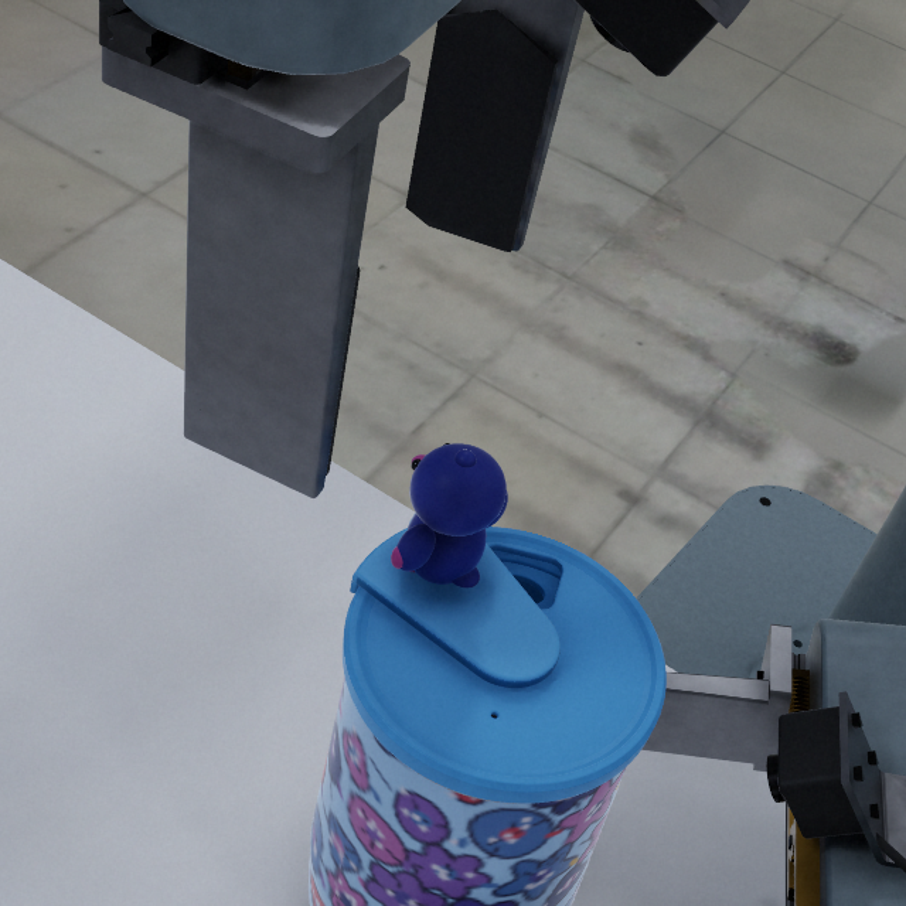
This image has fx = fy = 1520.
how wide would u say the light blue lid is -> About 8.1 centimetres, judging by the image.
